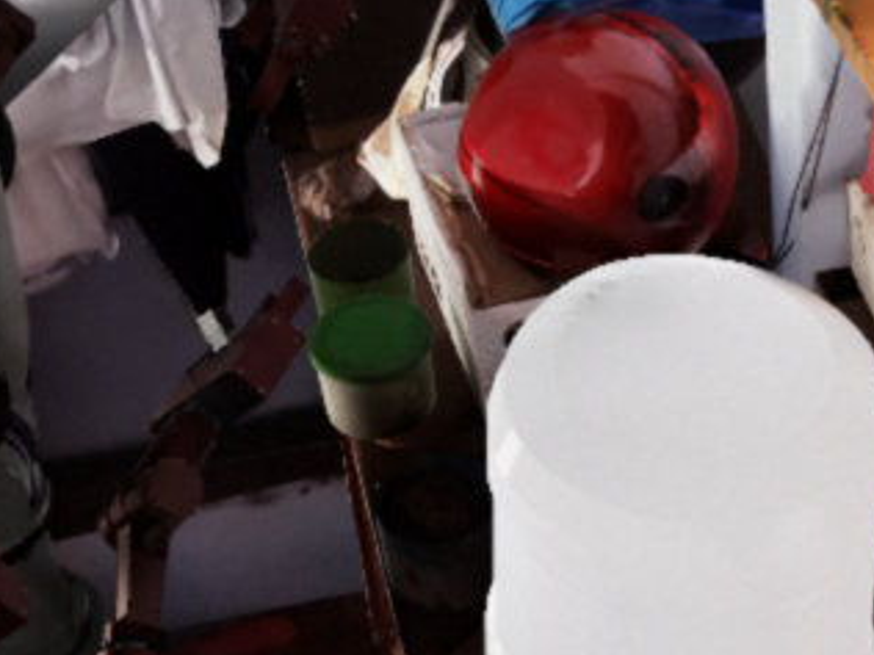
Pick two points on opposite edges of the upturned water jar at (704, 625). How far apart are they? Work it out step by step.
True size: about 22.3 cm
Opposite edges: (486, 624), (873, 627)
Size in the image = sqrt((873 - 486)^2 + (627 - 624)^2) = 387 px
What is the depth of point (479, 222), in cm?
216.4
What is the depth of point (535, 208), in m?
2.014
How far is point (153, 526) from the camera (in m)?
1.927
